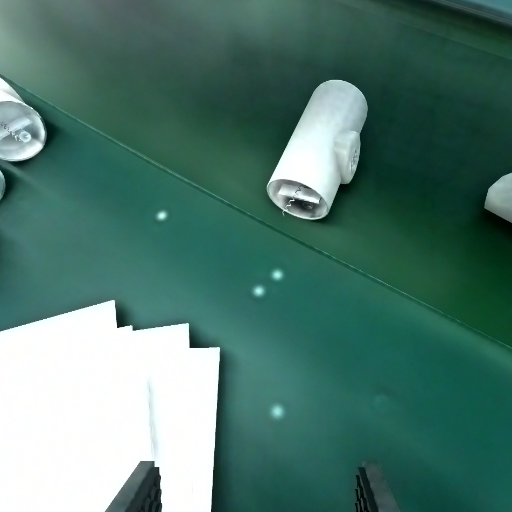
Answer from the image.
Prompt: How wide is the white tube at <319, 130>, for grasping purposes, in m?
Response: 0.051 metres

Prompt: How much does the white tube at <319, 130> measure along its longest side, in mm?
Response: 99 millimetres

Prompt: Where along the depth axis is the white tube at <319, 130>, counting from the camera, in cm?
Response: 19.5 centimetres

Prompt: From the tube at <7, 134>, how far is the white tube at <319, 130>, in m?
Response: 0.229 metres

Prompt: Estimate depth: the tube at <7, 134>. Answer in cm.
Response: 22.1 centimetres

